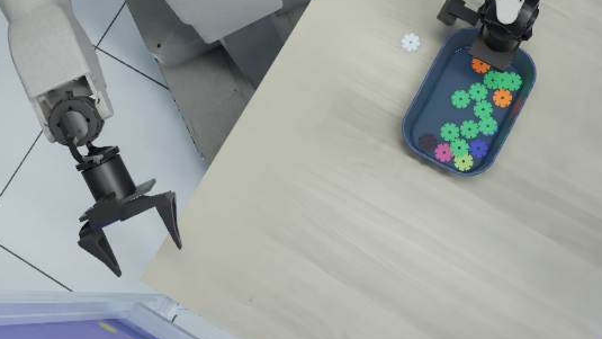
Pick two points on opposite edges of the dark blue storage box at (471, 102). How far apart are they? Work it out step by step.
True size ~ 17.0 cm
Edge pixels: (424, 78), (514, 124)
Apparent size = sqrt((514 - 424)**2 + (124 - 78)**2) = 101 px
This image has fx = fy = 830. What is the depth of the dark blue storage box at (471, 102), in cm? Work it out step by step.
Depth = focal length * true size / apparent size = 830 * 17.0 / 101 = 139.7 cm
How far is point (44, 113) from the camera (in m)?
1.117
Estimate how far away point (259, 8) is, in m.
1.522
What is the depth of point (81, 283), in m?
2.219
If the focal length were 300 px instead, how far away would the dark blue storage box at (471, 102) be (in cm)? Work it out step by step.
Depth = focal length * true size / apparent size = 300 * 17.0 / 101 = 50.5 cm
